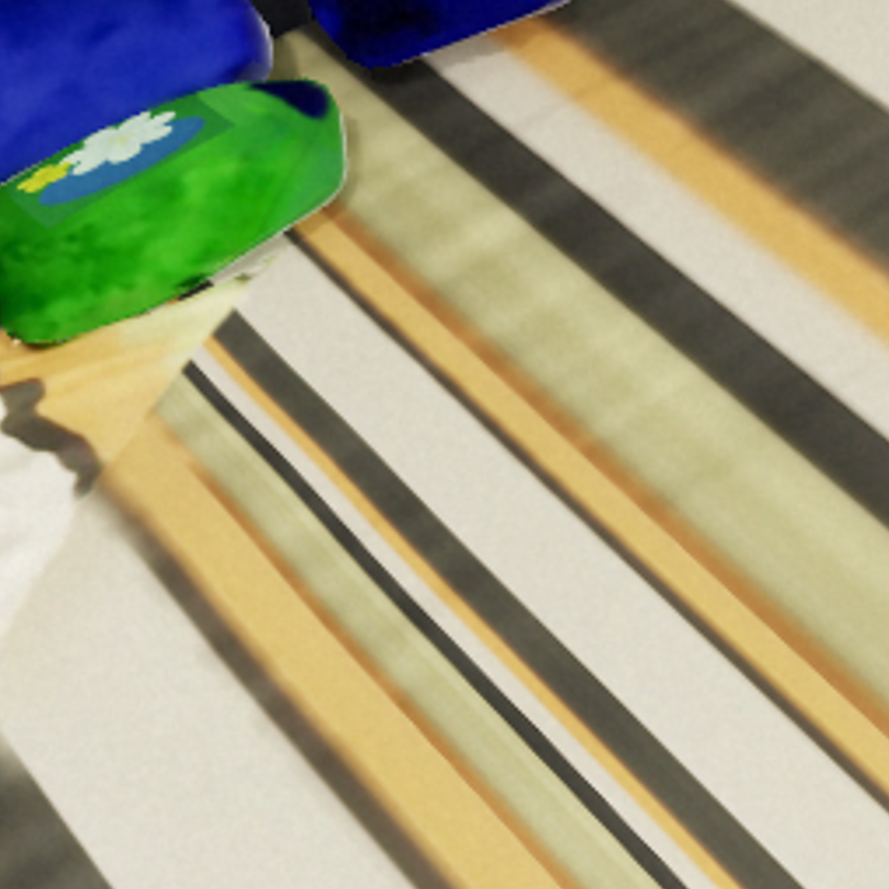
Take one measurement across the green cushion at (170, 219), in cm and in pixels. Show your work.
Physical size ~ 15.4 cm
Edges: (122, 122), (202, 283)
Apparent size = sqrt((202 - 122)**2 + (283 - 122)**2) = 180 px
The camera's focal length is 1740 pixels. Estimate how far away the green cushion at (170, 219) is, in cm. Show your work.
Distance = focal length * physical size / apparent size = 1740 * 15.4 / 180 = 148.9 cm
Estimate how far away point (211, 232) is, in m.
1.44
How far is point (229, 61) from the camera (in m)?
1.50
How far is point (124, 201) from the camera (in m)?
1.43
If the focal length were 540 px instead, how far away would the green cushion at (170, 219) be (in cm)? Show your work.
Distance = focal length * physical size / apparent size = 540 * 15.4 / 180 = 46.2 cm
